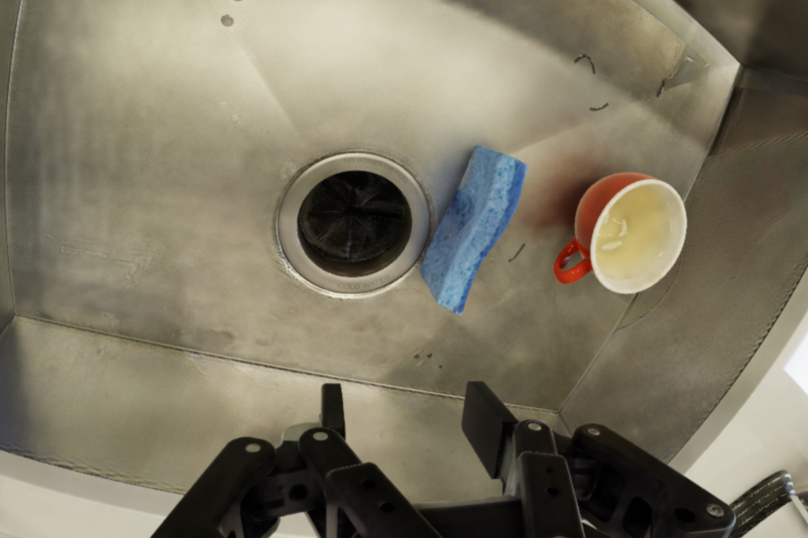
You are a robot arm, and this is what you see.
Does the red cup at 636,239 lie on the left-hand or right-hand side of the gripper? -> right
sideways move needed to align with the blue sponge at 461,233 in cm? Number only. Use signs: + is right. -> 6.2
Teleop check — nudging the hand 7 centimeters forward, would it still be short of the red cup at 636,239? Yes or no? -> yes
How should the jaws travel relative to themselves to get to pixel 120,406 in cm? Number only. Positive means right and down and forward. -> [-17.9, 6.1, 12.2]
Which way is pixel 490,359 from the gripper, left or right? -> right
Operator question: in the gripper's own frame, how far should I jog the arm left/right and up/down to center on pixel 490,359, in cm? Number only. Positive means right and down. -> [12.9, 6.8]
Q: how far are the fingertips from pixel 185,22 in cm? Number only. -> 26.7
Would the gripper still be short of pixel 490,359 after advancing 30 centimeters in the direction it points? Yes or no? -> no
